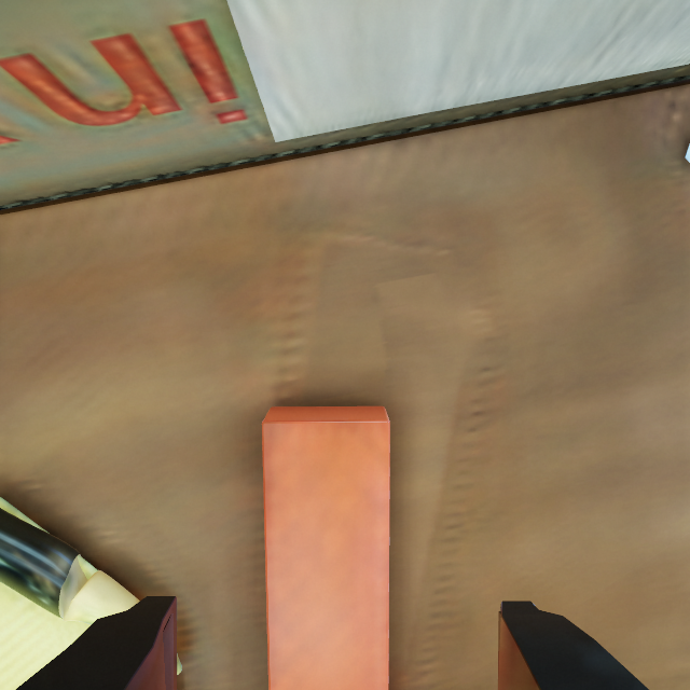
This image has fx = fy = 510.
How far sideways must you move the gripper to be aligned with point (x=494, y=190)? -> 0.037 metres to the right.
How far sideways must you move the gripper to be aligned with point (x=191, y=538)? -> 0.037 metres to the left.
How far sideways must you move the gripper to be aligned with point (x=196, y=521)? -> 0.035 metres to the left.
